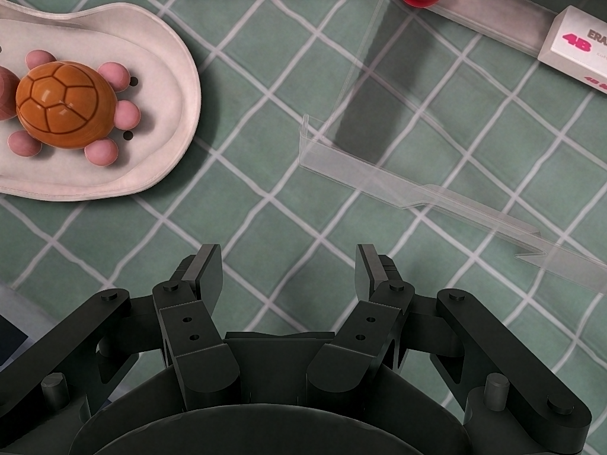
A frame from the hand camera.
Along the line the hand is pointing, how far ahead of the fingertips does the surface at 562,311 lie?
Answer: Approx. 48 mm
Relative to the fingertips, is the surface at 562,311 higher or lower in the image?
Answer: Lower
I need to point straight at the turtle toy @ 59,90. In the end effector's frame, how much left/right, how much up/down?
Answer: 113 mm left and 71 mm up
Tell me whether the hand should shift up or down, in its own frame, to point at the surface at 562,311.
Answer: Down
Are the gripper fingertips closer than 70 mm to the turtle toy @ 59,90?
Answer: No
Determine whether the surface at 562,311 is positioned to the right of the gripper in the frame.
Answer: Yes
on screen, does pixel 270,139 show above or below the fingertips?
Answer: Above
